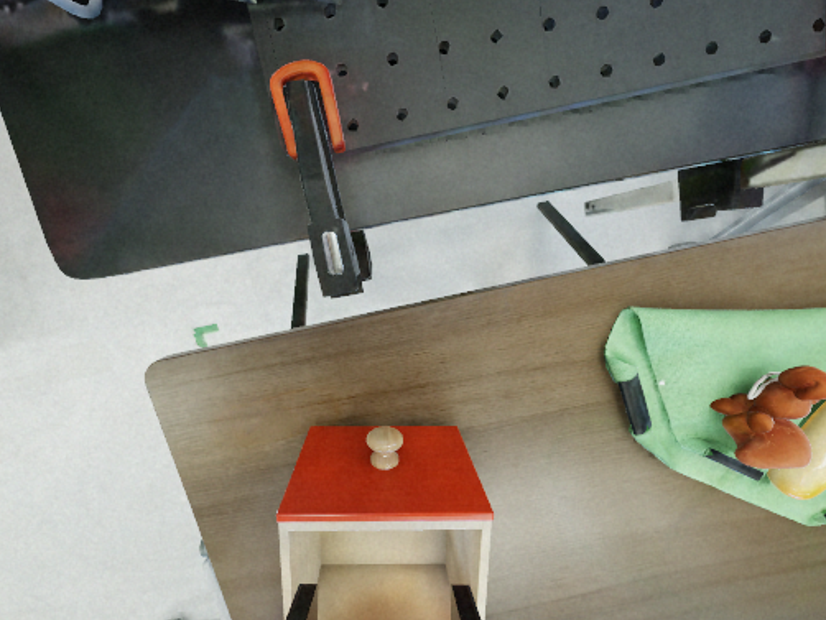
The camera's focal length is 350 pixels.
Query: How should the TCP move, along its own three axes, to reach the spot at pixel (530, 411)? [centimetres] Number only. Count right and down and forward as positive.
Result: (11.7, -5.2, 13.4)
Query: How should the TCP move, along its own three axes, to reach the reddish-brown plush toy? [centimetres] Number only. Use signs: + is right and down and forward.
Result: (25.0, -5.6, 8.3)
Query: What's the lateral misalignment of the spot at pixel (780, 543) relative to the jaws? [centimetres] Number only. Count right as positive.
Result: 34.7
Query: Am I, at my fingertips, closer than 50 cm to the spot at pixel (718, 555)? True or false?
Result: True.
Query: If the hand keeps moving straight where it points, how far until the fingertips are level with the spot at pixel (780, 543)? [centimetres] Number only.
Result: 17.5
